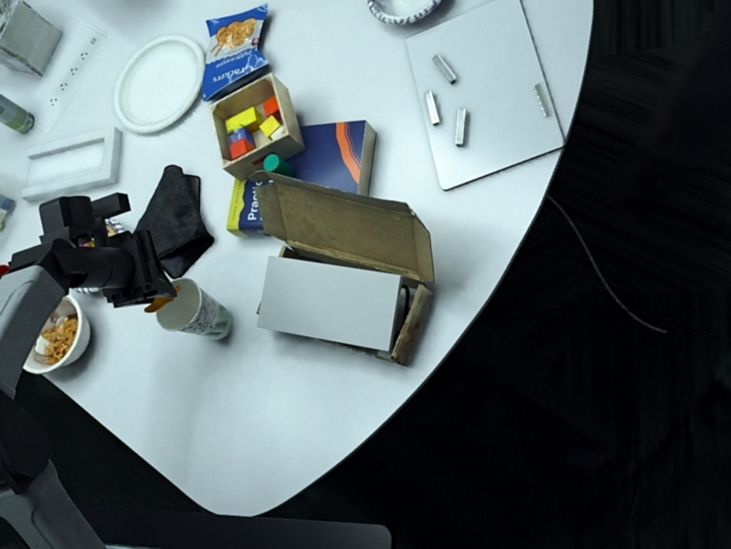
### the depth at the white rectangular tray located at [71, 175] in feet? A rough figure will do.
5 ft

### the depth at the white plate located at [150, 104] in feet? A rough figure will do.
5 ft

### the depth at the white slab located at [367, 319] in feet? A rough figure will do.
4 ft

### the depth at point [717, 16] in feet? A rough figure will do.
7 ft

### the depth at the blue snack bag located at [233, 59] in feet? A rough figure will do.
5 ft

### the depth at the white board located at [491, 30] in feet? A rough figure will do.
4 ft

### How far is the white slab located at [367, 319] from the blue snack bag located at [233, 59] in feet? A rough figure will do.
2 ft

